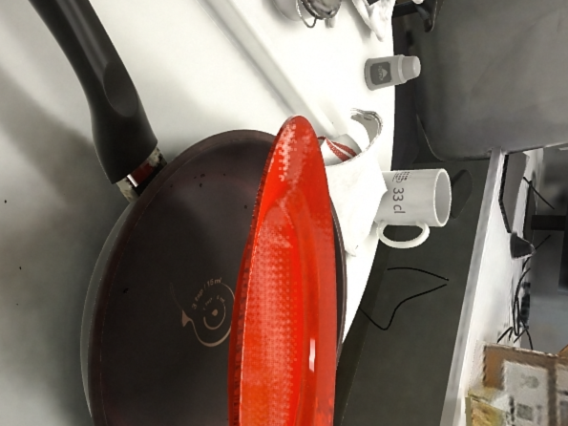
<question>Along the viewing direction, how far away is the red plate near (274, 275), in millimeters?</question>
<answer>256 mm</answer>
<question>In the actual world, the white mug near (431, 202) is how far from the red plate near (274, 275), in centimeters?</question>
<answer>42.7 cm</answer>
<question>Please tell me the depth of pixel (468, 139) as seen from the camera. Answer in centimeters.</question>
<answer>147.5 cm</answer>
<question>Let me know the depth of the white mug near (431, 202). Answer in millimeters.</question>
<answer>627 mm</answer>
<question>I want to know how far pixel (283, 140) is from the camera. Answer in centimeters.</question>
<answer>20.5 cm</answer>
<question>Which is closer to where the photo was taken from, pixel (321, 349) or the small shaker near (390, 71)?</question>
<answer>Pixel (321, 349)</answer>
